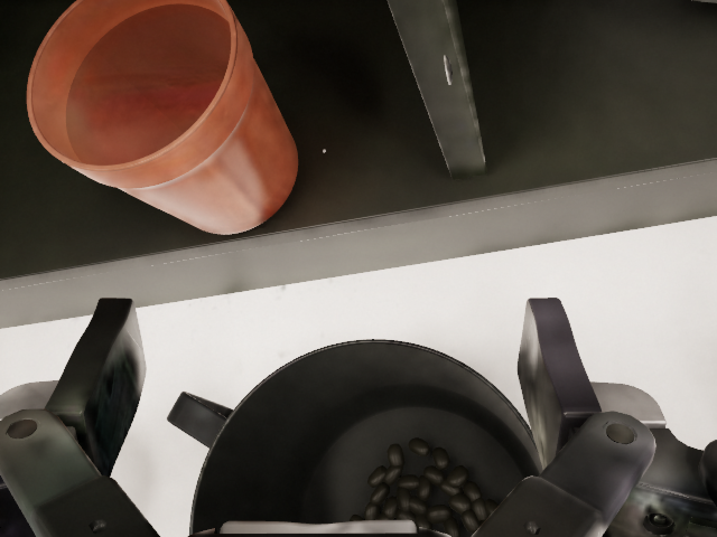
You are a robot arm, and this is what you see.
Question: Tell me the distance between the camera and the orange cup near (184, 109). Report lengths in millimetres. Digits only.
Answer: 311

Question: Okay, the point at (278, 148) versus the point at (658, 424): which one's closer to the camera?
Answer: point at (658, 424)

Question: Given 670 millimetres, is the dark beans near (455, 499) nearer the camera than that?
Answer: Yes

Question: Looking at this photo, would you say the point at (202, 393) is nearer to the camera than the point at (193, 536)?
Answer: No

Question: Give me the depth of the point at (690, 281). Report lengths in millimetres. Digits only.
Answer: 331

Question: Using depth, how far is the point at (658, 424) from the dark beans near (455, 499) (millimetres)? Digits only.
Answer: 197

